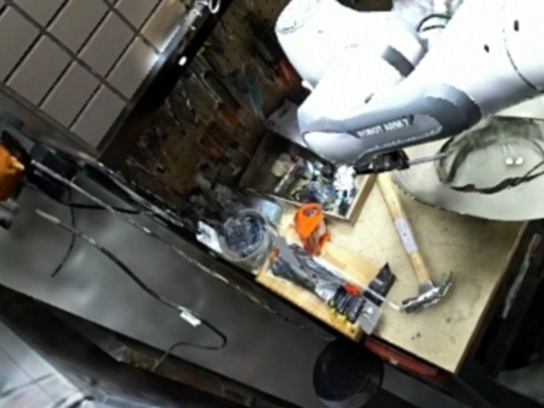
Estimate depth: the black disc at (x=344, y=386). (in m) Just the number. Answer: 1.24
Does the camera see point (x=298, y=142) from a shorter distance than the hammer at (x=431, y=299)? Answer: No.
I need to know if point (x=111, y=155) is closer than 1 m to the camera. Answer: Yes.
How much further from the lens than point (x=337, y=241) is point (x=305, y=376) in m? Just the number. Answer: 0.63
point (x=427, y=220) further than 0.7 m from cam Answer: Yes.
